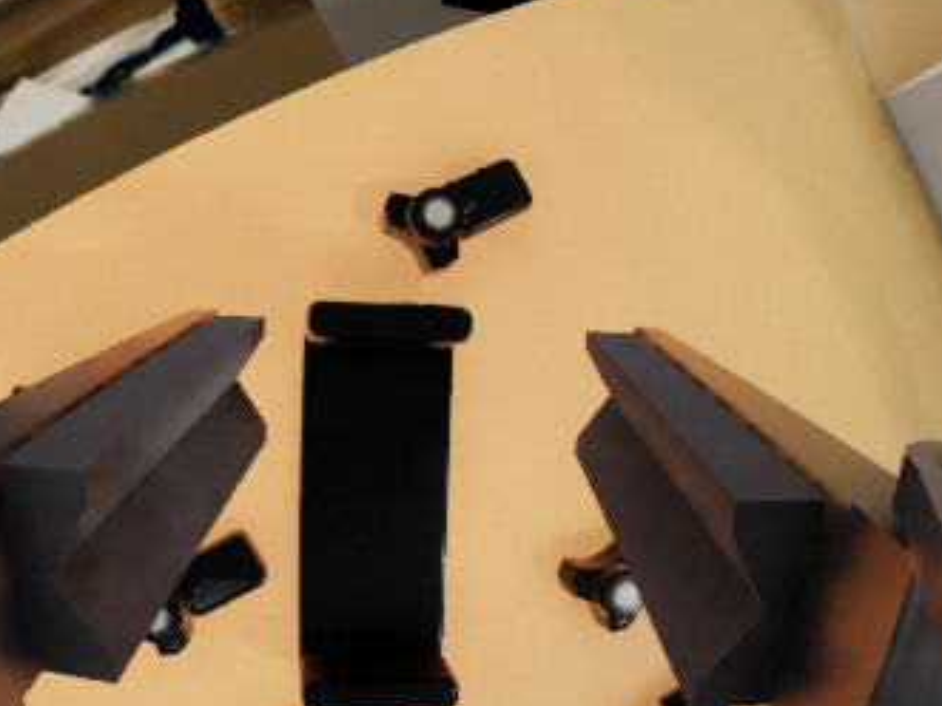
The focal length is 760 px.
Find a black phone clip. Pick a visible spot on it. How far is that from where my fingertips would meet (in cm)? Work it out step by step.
Where the fingertips would meet: pixel (423, 381), depth ≈ 11.5 cm
Black phone clip: pixel (362, 488), depth ≈ 14.8 cm
Forward = object depth - fingertip depth = 14.8 - 11.5 = 3.3 cm
Right of the fingertips ≈ -1.3 cm
Down from the fingertips ≈ 2.1 cm
Distance = √(forward² + right² + down²) = √(3.3² + (-1.3)² + 2.1²) = 4.1 cm
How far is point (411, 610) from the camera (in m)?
0.149
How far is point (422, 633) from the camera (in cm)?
15.0
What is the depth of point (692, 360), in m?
0.091
